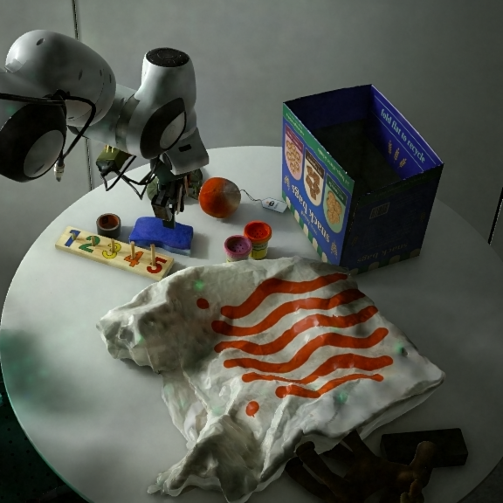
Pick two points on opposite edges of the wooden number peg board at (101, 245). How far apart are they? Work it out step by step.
Physical size ≈ 22.1 cm
Opposite edges: (62, 233), (171, 267)
Apparent size = √((171 − 62)² + (267 − 233)²) = 114 px
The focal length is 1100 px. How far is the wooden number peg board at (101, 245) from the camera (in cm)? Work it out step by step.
Distance from the camera = focal length × physical size ÷ apparent size = 1100 × 22.1 ÷ 114 = 213.2 cm
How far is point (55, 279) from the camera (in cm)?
199.1
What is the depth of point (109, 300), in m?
1.954
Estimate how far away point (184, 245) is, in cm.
201.9
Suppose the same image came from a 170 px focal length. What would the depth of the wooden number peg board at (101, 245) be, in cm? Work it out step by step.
Distance from the camera = focal length × physical size ÷ apparent size = 170 × 22.1 ÷ 114 = 33.0 cm
